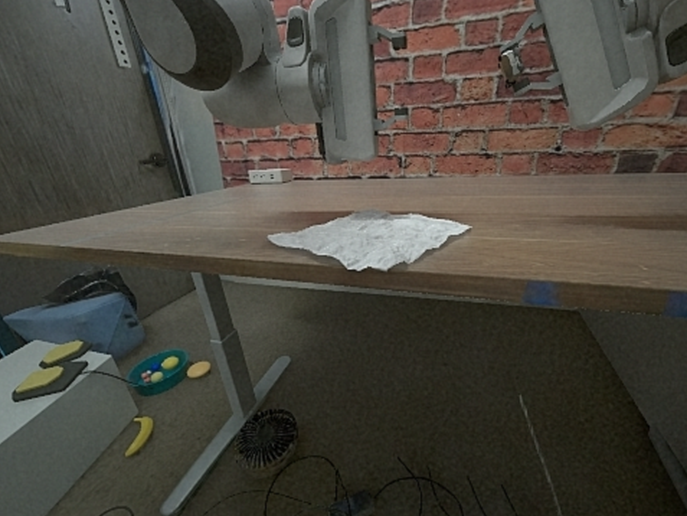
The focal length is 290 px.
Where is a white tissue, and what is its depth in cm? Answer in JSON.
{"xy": [344, 237], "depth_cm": 37.2}
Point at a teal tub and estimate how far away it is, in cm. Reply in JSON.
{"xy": [136, 378], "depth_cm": 133.4}
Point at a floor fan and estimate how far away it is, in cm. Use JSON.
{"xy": [258, 448], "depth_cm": 96.0}
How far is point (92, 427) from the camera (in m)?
1.003
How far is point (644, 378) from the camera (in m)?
1.070
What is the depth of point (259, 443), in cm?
94.8
